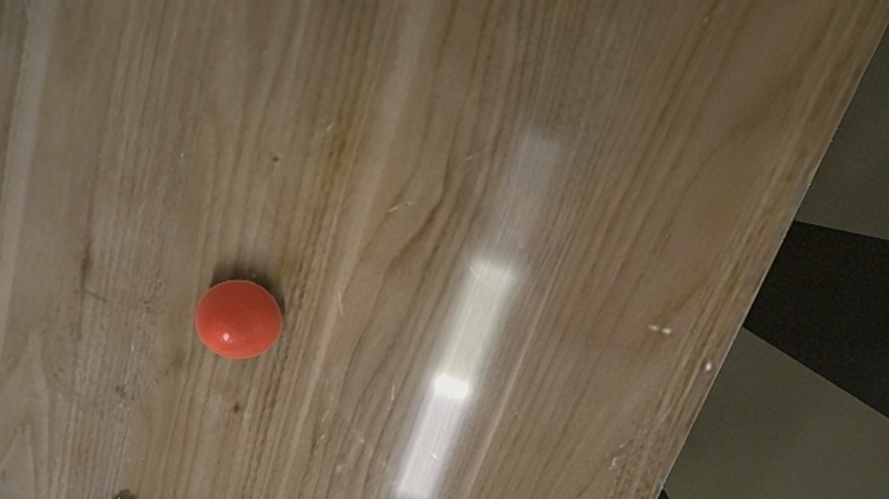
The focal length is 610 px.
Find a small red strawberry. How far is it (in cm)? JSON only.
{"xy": [231, 333], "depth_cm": 29.2}
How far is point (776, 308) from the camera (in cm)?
70.2
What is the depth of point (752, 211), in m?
0.32
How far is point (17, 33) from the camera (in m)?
0.30
